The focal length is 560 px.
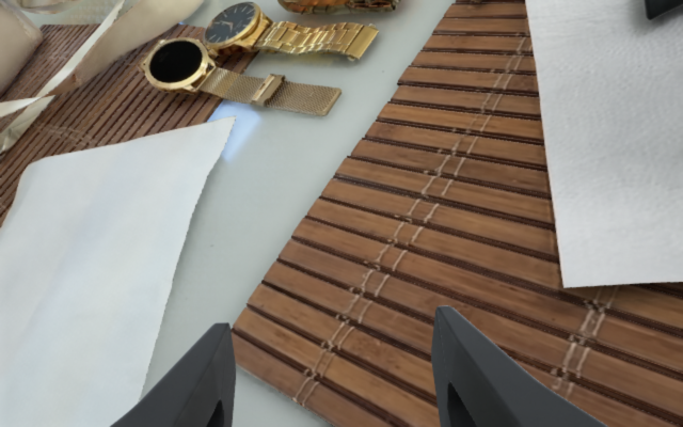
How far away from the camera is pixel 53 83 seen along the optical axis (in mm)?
507

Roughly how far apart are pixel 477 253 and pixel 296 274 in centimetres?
7.9

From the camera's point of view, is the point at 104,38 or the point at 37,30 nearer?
the point at 104,38

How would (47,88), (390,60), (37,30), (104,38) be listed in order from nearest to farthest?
1. (390,60)
2. (104,38)
3. (47,88)
4. (37,30)

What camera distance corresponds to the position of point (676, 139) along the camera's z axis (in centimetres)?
19.4

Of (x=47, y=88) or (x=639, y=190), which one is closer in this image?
(x=639, y=190)

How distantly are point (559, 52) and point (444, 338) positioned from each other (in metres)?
0.187

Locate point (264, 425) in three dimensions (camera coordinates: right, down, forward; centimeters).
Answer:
(-2.9, 8.0, 21.0)

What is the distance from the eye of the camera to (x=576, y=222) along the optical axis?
190 millimetres

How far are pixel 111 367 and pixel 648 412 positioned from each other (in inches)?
8.75

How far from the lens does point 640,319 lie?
0.552 feet

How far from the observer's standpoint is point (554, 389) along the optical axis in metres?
0.168

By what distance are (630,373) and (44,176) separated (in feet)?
1.264

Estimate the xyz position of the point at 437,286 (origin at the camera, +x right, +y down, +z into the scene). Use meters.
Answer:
(0.035, 0.027, 0.207)

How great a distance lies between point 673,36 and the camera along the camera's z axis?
0.721 ft

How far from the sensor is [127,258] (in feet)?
0.992

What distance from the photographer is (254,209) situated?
0.935 ft
